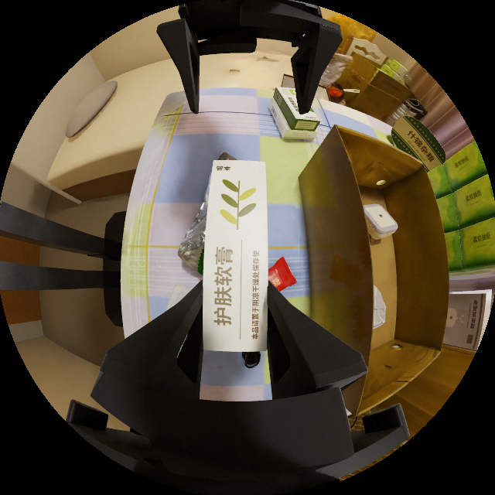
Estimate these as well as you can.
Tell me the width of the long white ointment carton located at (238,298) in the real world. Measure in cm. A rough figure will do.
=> 4 cm.
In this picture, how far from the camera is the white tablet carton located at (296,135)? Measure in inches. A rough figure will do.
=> 11 in.
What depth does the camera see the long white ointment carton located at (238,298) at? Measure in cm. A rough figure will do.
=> 9 cm.
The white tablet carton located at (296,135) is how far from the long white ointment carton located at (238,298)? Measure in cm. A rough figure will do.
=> 32 cm.
